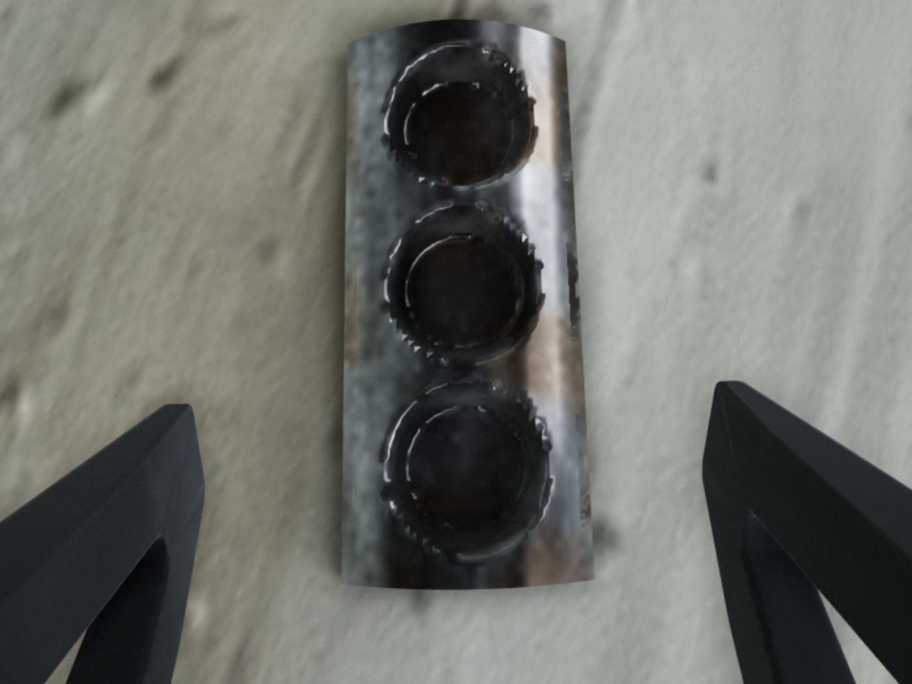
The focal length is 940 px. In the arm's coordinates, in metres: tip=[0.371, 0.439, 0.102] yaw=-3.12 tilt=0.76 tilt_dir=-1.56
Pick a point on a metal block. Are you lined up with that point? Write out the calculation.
Metal block: at (420, 200)
Going straight down, the gripper lands at: (450, 437)
Offset right in the picture ~ -0.004 m
Offset up in the picture ~ 0.030 m
Picture right, in the arm's axes = (cos(yaw), sin(yaw)) = (cos(-3.12), sin(-3.12)) = (-1.000, -0.022)
Picture up, in the arm's axes = (-sin(yaw), cos(yaw)) = (0.022, -1.000)
Move = offset right * picture right + offset up * picture up = -0.004 * (-1.000, -0.022) + 0.030 * (0.022, -1.000) = (0.005, -0.030) m
New position = tip + move = (0.371, 0.439) + (0.005, -0.030) = (0.376, 0.409) m
Distance to move = sqrt(0.005**2 + (-0.030)**2) = 0.030 m
Lined up (within 0.02 m)? 0.030 >= 0.02, so no
